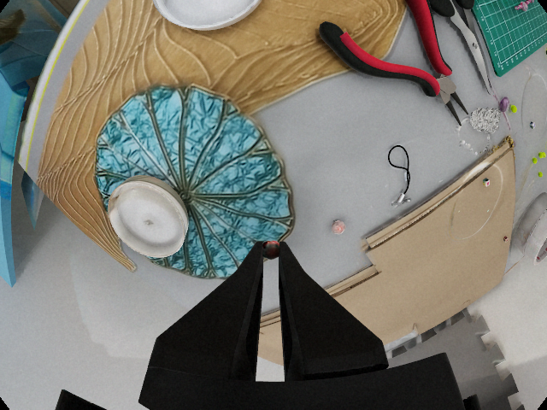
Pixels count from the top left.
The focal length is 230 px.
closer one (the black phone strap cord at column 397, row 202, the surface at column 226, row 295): The surface at column 226, row 295
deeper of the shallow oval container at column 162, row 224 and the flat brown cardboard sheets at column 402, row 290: The flat brown cardboard sheets
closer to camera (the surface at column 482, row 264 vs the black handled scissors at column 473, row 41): The black handled scissors at column 473, row 41
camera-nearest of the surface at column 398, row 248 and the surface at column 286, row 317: The surface at column 286, row 317
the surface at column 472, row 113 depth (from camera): 12.0 centimeters
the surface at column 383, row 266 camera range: 19.1 centimeters
